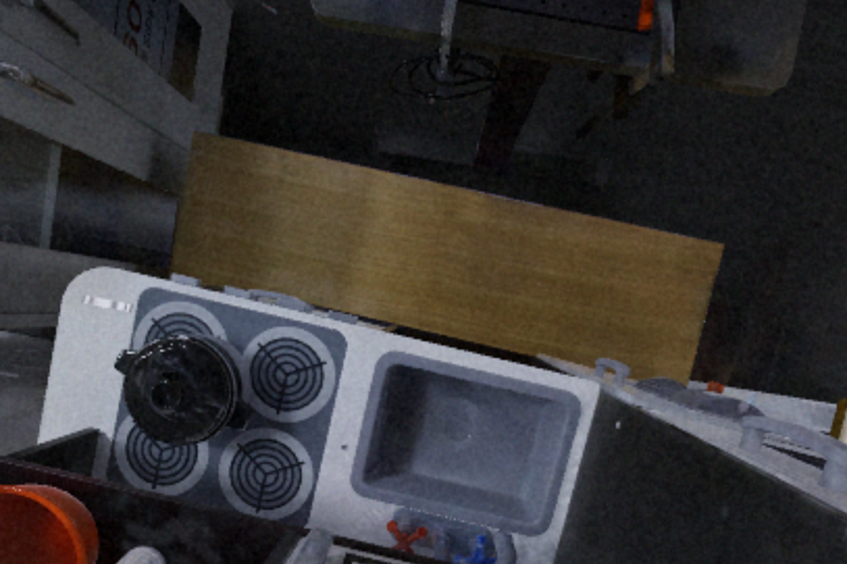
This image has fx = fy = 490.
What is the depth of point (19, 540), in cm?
39.2
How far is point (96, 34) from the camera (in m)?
0.918
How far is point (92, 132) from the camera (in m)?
0.951
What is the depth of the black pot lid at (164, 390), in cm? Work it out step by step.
Real span ≈ 11.7 cm
Endpoints: (122, 390), (234, 390)
Apparent span = 234 - 122 = 112 px
Distance = focal length * real span / apparent span = 490 * 11.7 / 112 = 51.2 cm
